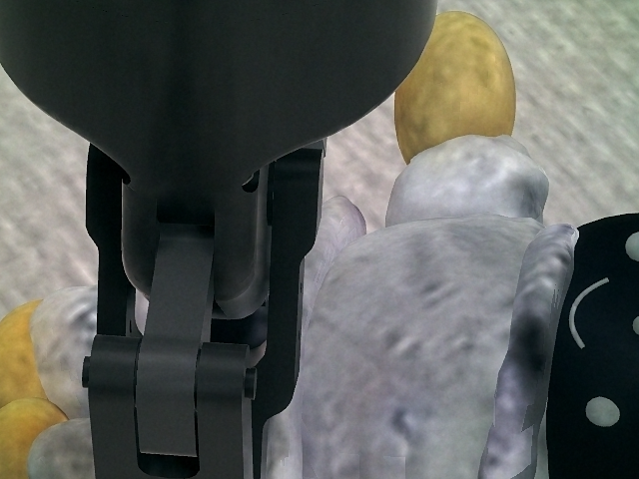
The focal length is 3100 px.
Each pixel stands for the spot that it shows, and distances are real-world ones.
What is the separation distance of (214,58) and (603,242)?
0.428 ft

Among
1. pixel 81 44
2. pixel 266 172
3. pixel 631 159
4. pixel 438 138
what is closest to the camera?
pixel 81 44

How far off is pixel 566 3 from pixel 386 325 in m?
0.235

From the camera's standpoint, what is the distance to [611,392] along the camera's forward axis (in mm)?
551

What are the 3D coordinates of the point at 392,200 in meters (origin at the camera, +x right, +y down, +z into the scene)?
(0.015, -0.008, 0.613)

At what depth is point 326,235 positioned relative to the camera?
58.8cm

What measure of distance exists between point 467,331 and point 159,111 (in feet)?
0.334

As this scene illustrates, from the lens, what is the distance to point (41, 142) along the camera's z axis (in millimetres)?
745

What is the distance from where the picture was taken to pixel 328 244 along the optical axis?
58.6 centimetres

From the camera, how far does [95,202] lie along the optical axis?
0.520 m

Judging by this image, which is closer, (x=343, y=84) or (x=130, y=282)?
(x=343, y=84)

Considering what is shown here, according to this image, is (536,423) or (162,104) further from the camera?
(536,423)

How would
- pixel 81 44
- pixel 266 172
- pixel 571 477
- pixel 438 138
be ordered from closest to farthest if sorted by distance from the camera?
pixel 81 44 → pixel 266 172 → pixel 571 477 → pixel 438 138

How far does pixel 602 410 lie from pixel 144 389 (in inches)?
4.04

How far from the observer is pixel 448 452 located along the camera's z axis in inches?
21.67

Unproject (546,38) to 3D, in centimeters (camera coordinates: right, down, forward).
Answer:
(5.6, -5.0, 77.0)

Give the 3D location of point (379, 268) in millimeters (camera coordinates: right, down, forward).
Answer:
(11, 5, 575)

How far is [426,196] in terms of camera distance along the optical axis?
606mm

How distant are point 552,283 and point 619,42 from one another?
0.699 feet

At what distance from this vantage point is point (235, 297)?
0.505 meters

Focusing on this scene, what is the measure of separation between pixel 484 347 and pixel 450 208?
0.168 feet

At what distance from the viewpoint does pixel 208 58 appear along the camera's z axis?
1.542 ft

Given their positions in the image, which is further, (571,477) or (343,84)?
(571,477)
